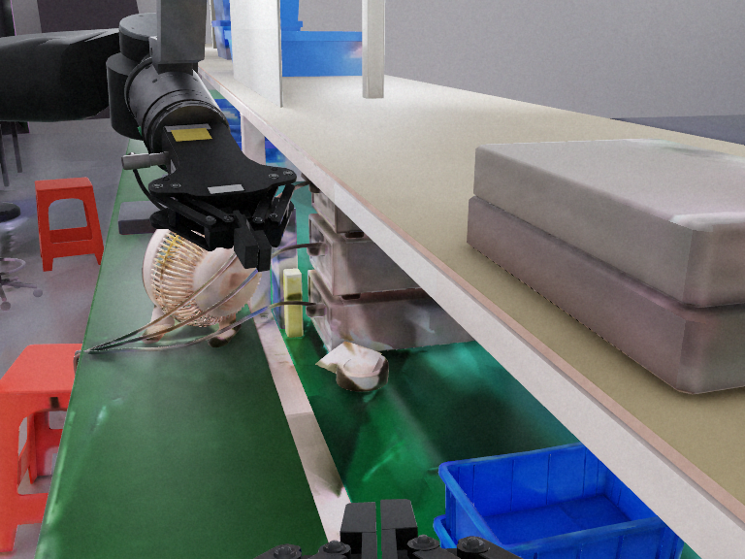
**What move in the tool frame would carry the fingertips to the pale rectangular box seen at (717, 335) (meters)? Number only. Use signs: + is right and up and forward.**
(0.113, 0.042, 0.061)

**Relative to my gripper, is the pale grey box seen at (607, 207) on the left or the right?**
right

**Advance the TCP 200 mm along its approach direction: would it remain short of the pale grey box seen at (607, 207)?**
Nope

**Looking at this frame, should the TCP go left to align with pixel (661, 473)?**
Nope

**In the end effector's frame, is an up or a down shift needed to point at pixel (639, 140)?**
up

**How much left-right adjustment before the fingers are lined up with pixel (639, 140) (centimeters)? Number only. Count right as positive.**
15.5

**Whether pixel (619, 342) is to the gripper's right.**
Yep

